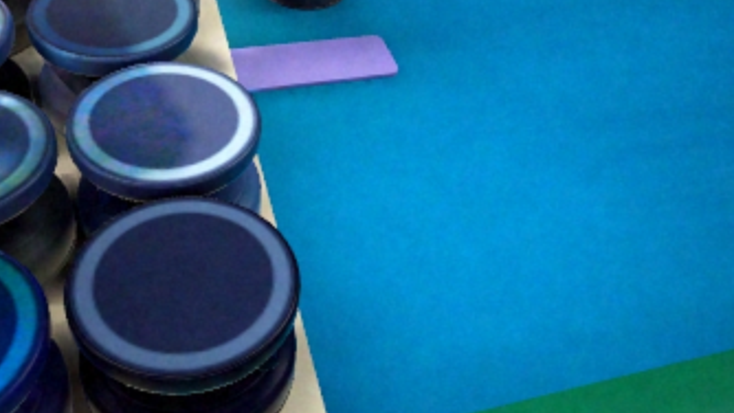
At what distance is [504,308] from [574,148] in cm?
13.5

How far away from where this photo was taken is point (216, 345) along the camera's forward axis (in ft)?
0.649

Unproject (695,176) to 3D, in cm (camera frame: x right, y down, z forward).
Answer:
(19.3, -1.8, 47.4)

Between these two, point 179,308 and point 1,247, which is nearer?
point 179,308

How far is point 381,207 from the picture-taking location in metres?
0.428

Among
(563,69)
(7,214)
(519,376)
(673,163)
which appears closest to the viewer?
(7,214)

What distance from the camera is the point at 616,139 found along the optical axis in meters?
0.490

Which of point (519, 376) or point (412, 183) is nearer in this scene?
point (519, 376)

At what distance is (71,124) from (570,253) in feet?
0.881

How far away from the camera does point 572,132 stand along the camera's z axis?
1.605ft

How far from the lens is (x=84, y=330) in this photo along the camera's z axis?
19.6 cm

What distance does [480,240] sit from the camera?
1.376ft

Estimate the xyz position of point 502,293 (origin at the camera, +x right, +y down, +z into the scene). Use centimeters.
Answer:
(6.7, 4.3, 39.7)

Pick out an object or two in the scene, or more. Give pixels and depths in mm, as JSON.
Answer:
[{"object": "dark spool-shaped cylinder", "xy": [176, 297], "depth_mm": 206}]

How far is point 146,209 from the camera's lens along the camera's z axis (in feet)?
0.740

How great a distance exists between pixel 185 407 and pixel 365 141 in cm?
27.0

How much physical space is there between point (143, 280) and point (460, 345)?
0.198 metres

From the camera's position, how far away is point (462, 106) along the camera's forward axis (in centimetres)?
49.5
